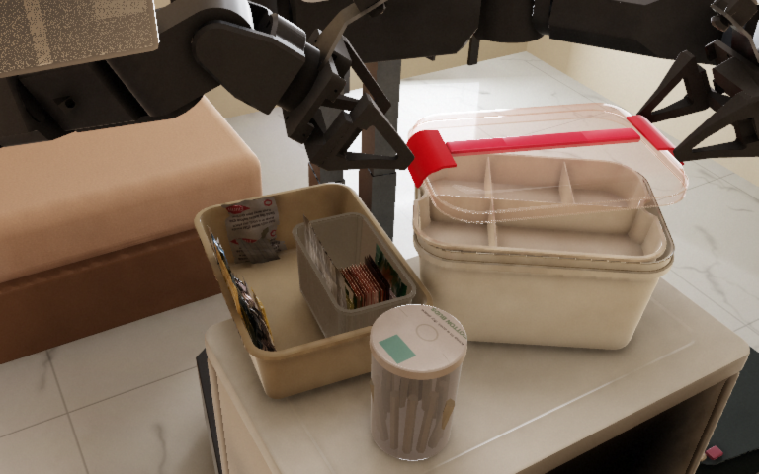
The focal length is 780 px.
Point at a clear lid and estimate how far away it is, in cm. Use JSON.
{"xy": [515, 154], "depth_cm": 72.1}
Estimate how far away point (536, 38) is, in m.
1.125
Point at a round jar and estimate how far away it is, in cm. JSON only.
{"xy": [400, 408], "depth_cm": 63.7}
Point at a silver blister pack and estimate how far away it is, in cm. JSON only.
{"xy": [339, 277], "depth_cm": 71.9}
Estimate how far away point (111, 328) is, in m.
2.231
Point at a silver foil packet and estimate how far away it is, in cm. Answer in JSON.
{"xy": [252, 216], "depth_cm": 85.9}
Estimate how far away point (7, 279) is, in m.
1.999
